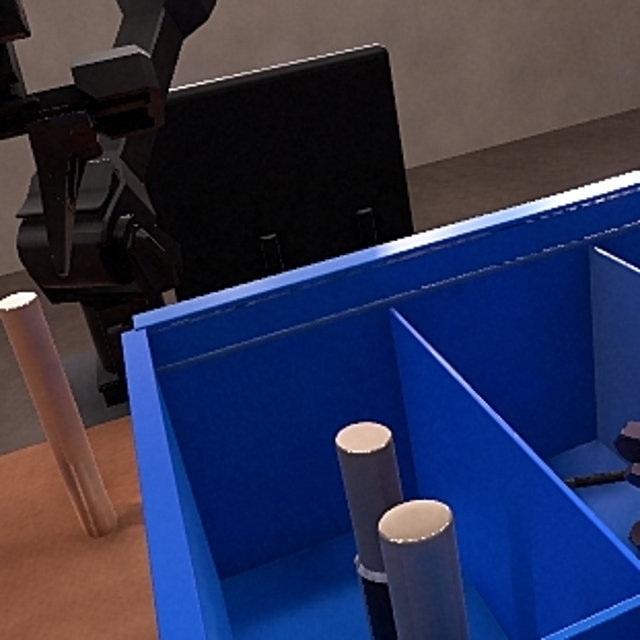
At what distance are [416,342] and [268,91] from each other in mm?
780

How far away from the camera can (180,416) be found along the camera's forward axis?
331 mm

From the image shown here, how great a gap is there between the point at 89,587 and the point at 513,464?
0.794ft

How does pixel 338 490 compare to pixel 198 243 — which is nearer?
pixel 338 490

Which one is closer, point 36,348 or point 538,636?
point 538,636

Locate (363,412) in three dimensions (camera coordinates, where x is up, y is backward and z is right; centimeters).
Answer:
(-4.2, -35.8, 2.0)

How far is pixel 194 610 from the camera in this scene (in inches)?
6.93

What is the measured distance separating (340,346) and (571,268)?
0.119 m

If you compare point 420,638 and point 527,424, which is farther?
point 527,424

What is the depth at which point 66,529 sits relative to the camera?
0.434 m

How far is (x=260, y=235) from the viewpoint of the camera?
109.5 cm

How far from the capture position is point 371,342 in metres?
0.344

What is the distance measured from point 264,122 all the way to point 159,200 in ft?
0.592

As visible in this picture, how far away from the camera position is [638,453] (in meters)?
0.328

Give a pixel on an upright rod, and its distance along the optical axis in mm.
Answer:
(29,354), 370 mm

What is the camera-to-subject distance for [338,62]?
3.368ft

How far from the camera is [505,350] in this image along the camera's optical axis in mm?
368

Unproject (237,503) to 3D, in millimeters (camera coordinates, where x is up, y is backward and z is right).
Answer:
(-83, -357, -38)
